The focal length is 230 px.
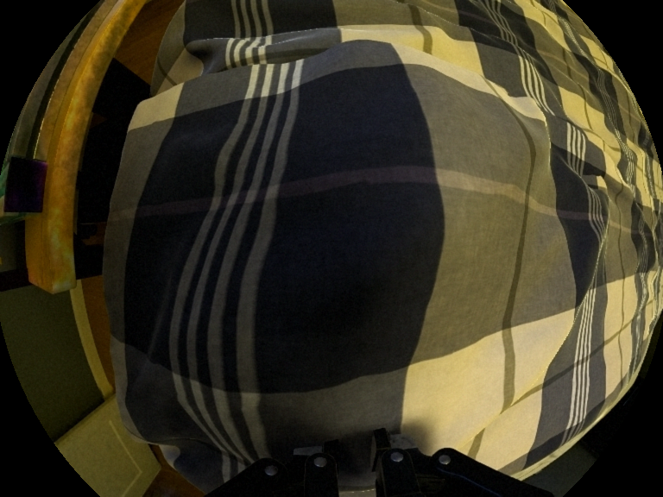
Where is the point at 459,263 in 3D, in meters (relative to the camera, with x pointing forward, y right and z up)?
(0.079, 0.048, -0.006)

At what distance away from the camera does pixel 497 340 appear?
105 millimetres

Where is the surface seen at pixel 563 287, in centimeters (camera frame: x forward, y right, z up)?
(10.8, 16.7, -2.8)

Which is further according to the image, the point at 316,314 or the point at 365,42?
the point at 365,42

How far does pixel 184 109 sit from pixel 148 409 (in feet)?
0.63

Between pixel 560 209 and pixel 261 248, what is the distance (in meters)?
0.22

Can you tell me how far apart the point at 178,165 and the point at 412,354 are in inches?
5.94

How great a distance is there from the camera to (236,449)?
0.244 feet

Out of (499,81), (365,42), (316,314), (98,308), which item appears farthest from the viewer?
(98,308)

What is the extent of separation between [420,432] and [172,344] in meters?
0.12

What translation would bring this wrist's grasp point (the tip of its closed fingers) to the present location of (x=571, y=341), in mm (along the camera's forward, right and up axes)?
(12, 206, 6)

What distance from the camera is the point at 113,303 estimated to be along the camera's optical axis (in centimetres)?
9.7

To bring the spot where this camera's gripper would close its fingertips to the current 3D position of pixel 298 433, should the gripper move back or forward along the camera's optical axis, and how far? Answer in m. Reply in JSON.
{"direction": "back", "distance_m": 0.035}

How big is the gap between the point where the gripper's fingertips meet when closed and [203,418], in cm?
7.7

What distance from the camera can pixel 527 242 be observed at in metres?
0.11

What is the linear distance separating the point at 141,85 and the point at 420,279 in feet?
1.81

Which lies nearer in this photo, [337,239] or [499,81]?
[337,239]

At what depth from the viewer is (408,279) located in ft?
0.24

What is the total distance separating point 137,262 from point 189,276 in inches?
2.08

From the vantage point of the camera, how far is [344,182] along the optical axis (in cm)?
8.1

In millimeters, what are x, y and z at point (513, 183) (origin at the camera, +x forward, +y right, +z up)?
(83, 85, 30)

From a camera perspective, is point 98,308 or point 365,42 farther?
point 98,308

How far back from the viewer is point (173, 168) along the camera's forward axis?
0.350ft

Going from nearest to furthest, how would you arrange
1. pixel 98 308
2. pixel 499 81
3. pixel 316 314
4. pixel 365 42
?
pixel 316 314, pixel 365 42, pixel 499 81, pixel 98 308

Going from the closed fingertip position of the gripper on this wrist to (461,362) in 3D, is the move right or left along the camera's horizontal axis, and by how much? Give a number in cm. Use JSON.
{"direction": "right", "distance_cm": 5.4}

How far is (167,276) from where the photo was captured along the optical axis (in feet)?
0.29

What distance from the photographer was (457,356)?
0.308 ft
